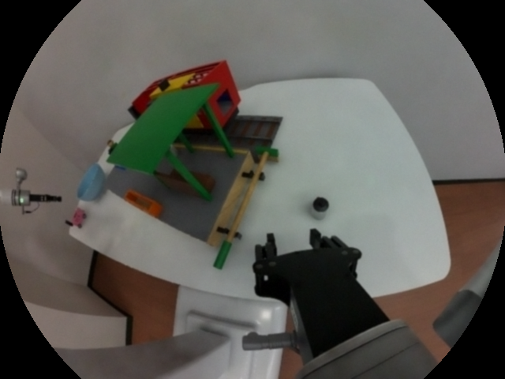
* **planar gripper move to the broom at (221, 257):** left: 9 cm, down: 4 cm
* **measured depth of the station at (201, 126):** 36 cm
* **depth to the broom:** 23 cm
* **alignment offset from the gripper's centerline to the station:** left: 16 cm, up: 17 cm
